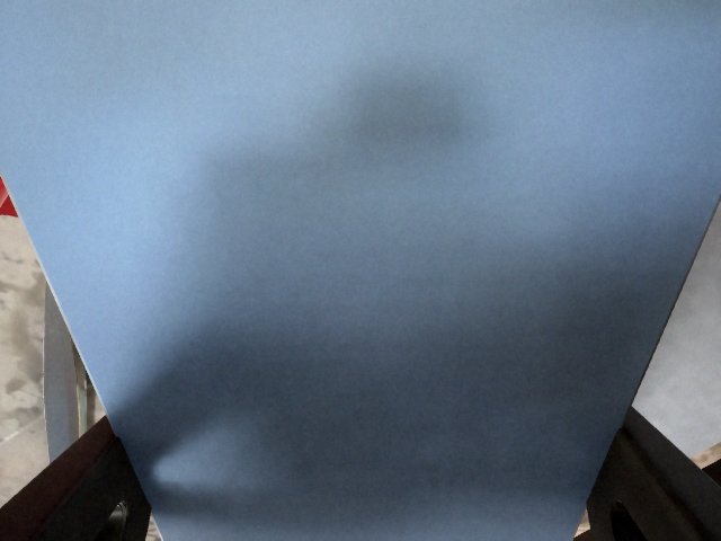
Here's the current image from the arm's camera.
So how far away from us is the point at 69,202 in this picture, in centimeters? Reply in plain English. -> Along the camera's viewing axis, the point at 69,202 is 6.2 centimeters out.
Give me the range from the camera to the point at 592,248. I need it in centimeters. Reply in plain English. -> The point at 592,248 is at a depth of 6.7 centimeters.
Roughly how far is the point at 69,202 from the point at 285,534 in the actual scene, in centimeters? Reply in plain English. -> The direct distance between the point at 69,202 and the point at 285,534 works out to 7.2 centimeters.
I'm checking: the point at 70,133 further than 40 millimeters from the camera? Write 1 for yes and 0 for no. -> 1
